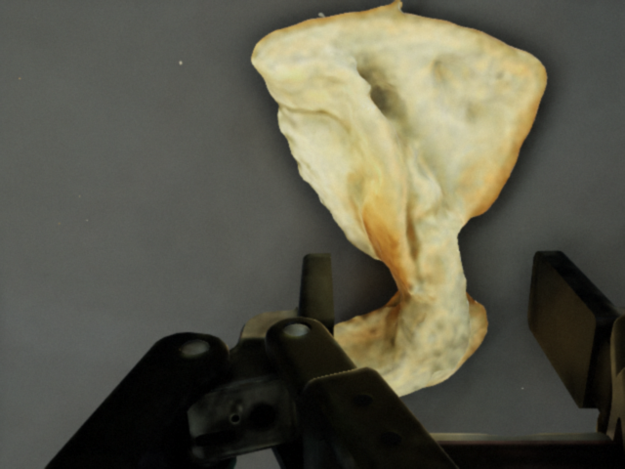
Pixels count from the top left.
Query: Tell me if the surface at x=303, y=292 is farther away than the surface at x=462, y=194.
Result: no
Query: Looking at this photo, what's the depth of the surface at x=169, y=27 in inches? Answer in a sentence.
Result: The surface at x=169, y=27 appears at a camera distance of 6.5 inches.
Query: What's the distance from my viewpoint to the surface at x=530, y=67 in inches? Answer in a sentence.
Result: From the lens, the surface at x=530, y=67 is about 6.1 inches away.
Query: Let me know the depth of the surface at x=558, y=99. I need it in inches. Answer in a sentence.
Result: The camera sees the surface at x=558, y=99 at a depth of 6.7 inches.
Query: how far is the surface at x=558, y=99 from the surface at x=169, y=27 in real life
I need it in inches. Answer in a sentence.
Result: In the real scene, the surface at x=169, y=27 and the surface at x=558, y=99 are separated by 4.0 inches, point to point.
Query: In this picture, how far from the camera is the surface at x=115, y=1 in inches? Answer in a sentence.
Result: The surface at x=115, y=1 appears at a camera distance of 6.4 inches.
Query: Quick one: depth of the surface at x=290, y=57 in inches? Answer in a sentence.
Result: The surface at x=290, y=57 sits 5.9 inches from the camera.
